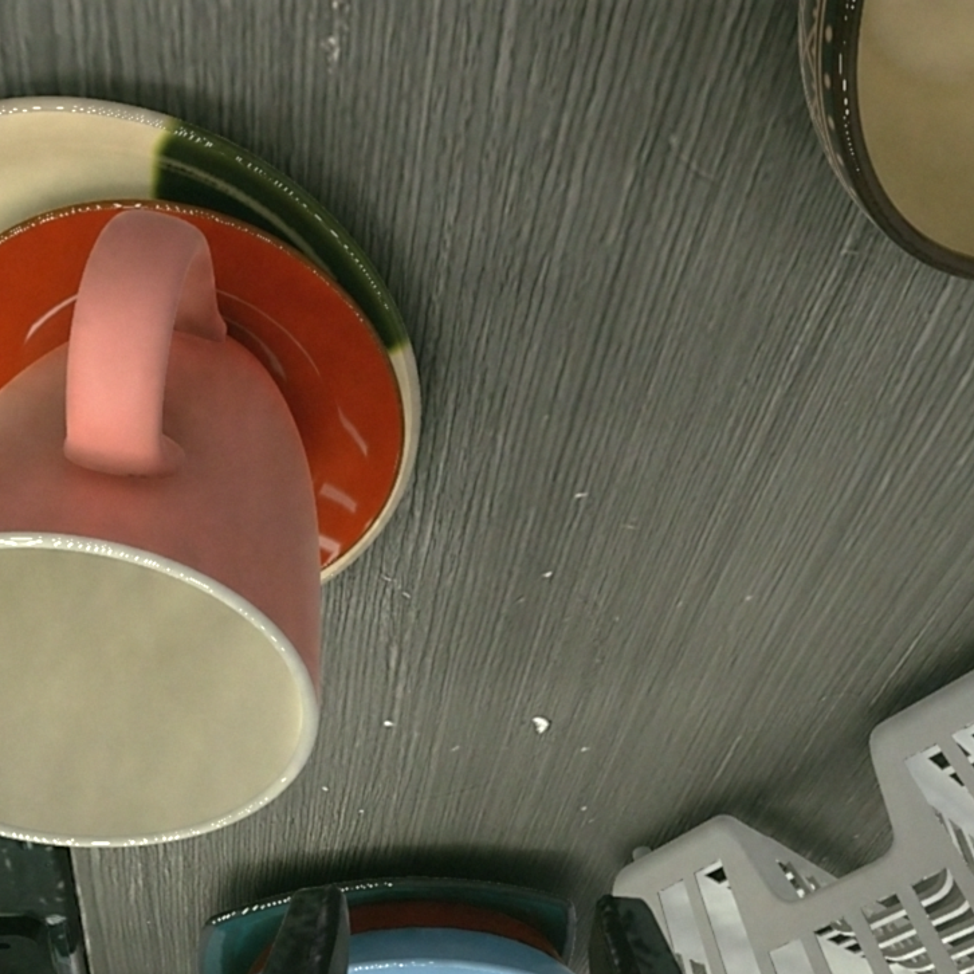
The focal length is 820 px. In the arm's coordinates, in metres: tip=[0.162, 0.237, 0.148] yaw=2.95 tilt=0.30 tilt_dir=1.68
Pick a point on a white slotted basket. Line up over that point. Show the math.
White slotted basket: pixel (769, 915)
Where the gripper would land: (412, 438)
Offset right in the image ≈ 0.134 m
Offset up in the image ≈ -0.200 m
Image right, in the arm's axes = (cos(yaw), sin(yaw)) = (cos(2.95), sin(2.95)) = (-0.982, 0.190)
Image up, in the arm's axes = (-sin(yaw), cos(yaw)) = (-0.190, -0.982)
Move = offset right × image right + offset up × image up = 0.134 × (-0.982, 0.190) + (-0.200) × (-0.190, -0.982) = (-0.094, 0.222) m
Goal = tip + move = (0.162, 0.237) + (-0.094, 0.222) = (0.068, 0.459) m
Length of the move = √((-0.094)² + 0.222²) = 0.241 m
Lined up already (within 0.02 m)? 0.241 ≥ 0.02, so no
